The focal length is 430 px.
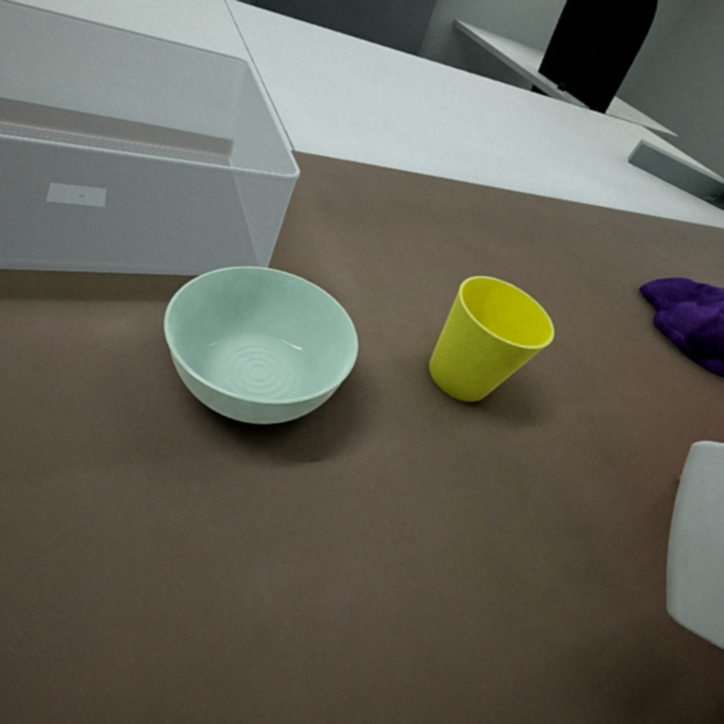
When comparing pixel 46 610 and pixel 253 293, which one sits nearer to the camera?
pixel 46 610

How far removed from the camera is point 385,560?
248mm

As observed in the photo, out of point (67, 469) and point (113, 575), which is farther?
point (67, 469)

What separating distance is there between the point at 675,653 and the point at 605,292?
0.44 m

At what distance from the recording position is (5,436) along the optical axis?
0.23 m

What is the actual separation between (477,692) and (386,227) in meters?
0.44

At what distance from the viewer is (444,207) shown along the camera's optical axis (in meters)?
0.60

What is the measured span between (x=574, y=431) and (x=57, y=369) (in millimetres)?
394

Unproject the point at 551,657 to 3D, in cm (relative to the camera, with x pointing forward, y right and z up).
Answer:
(24.1, 10.7, -16.7)

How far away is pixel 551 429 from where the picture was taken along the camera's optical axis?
36.5cm

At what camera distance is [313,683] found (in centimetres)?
20.0

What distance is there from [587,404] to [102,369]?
1.323 feet

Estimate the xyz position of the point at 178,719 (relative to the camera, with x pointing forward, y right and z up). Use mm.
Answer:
(178, -77, -150)

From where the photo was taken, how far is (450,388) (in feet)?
1.14

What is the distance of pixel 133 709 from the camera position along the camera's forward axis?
17.6 cm

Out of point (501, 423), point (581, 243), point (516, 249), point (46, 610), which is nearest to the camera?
point (46, 610)

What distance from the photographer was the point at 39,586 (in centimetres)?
19.3

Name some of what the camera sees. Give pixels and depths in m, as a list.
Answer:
- light green bowl [250, 326]: 0.324 m
- yellow cup [473, 357]: 0.314 m
